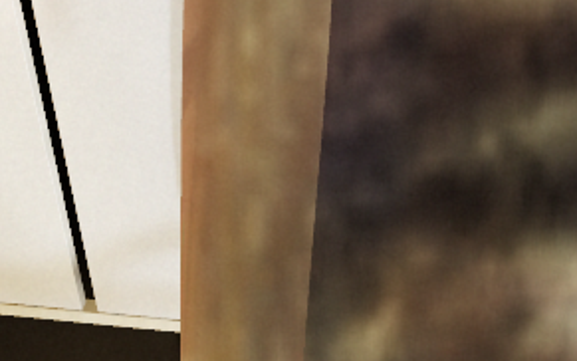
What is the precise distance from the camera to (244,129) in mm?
118

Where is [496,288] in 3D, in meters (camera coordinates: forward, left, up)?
(0.109, -0.017, -0.009)

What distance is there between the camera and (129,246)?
1475 millimetres

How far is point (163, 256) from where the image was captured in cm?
147.2

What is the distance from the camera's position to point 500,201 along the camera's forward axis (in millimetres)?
109

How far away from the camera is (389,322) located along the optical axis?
0.110 m

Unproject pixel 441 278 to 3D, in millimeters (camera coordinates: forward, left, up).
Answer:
(109, -13, -8)

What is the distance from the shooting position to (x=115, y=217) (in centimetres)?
145.3

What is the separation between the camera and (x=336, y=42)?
0.113 m

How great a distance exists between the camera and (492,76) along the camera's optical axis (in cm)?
10.9

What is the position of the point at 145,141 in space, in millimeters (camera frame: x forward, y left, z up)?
(1382, 150, 41)

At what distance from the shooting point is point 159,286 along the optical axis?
4.924 feet
